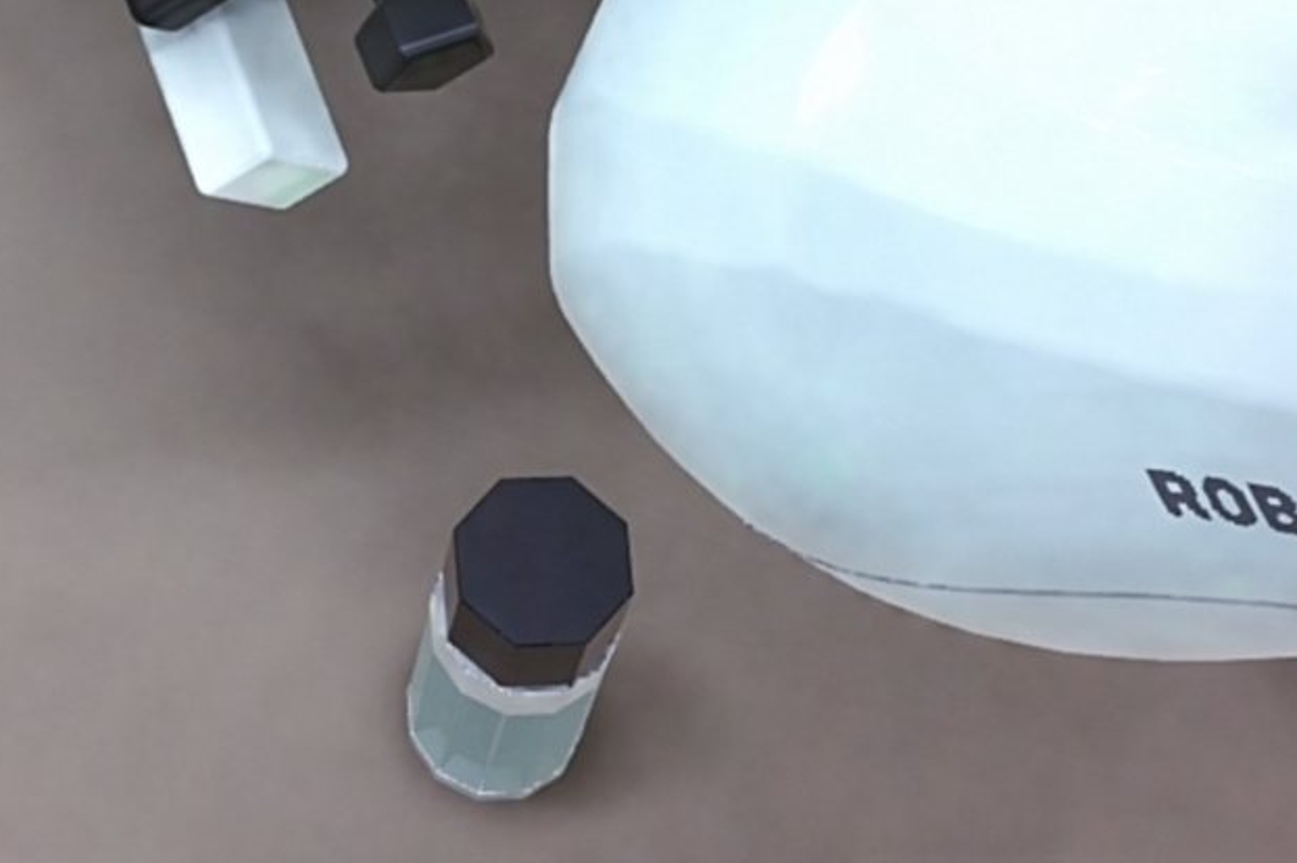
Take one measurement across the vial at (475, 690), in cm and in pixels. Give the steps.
Real span ≈ 2.7 cm
Opposite edges: (413, 674), (585, 721)
Span in the image = √((585 − 413)² + (721 − 674)²) = 178 px
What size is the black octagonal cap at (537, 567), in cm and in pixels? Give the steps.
Real span ≈ 3.0 cm
Opposite edges: (534, 477), (541, 685)
Span in the image = √((541 − 534)² + (685 − 477)²) = 208 px
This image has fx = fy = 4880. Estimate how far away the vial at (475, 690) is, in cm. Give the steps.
Depth = focal length × real span ÷ span in the image = 4880 × 2.7 ÷ 178 = 74.0 cm
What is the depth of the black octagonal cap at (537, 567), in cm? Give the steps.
Depth = focal length × real span ÷ span in the image = 4880 × 3.0 ÷ 208 = 70.4 cm
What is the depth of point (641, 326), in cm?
45.8
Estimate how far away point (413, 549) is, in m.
0.748
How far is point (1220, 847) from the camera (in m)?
0.730
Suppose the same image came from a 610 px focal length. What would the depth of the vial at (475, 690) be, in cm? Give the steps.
Depth = focal length × real span ÷ span in the image = 610 × 2.7 ÷ 178 = 9.3 cm
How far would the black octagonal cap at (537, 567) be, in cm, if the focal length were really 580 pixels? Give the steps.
Depth = focal length × real span ÷ span in the image = 580 × 3.0 ÷ 208 = 8.4 cm
